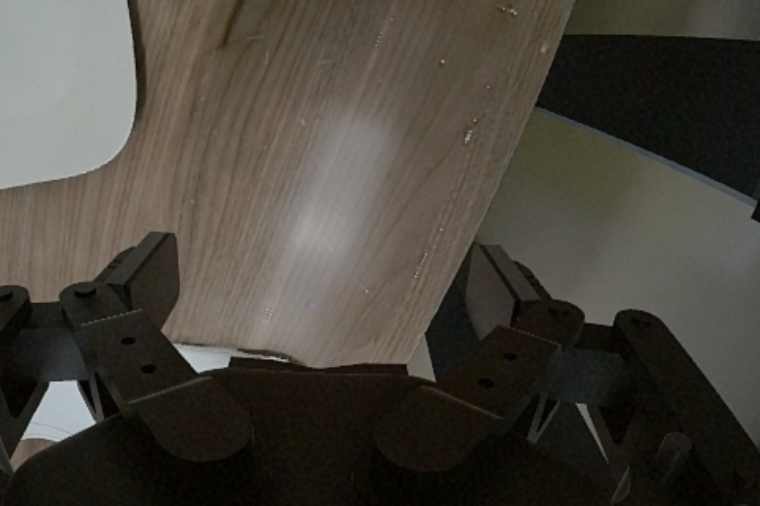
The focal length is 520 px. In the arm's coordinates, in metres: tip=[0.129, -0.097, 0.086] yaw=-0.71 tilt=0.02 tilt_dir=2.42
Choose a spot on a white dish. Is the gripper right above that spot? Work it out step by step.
White dish: at (40, 8)
Where the gripper would land: (336, 143)
Offset right in the picture ~ -0.207 m
Offset up in the picture ~ 0.090 m
Picture right, in the arm's axes = (cos(yaw), sin(yaw)) = (cos(-0.71), sin(-0.71)) = (0.758, -0.652)
Picture up, in the arm's axes = (-sin(yaw), cos(yaw)) = (0.652, 0.758)
Move = offset right * picture right + offset up * picture up = -0.207 * (0.758, -0.652) + 0.090 * (0.652, 0.758) = (-0.098, 0.203) m
Target = tip + move = (0.129, -0.097) + (-0.098, 0.203) = (0.031, 0.106) m
Length of the move = sqrt((-0.098)**2 + 0.203**2) = 0.225 m
Lined up (within 0.02 m)? 0.225 >= 0.02, so no
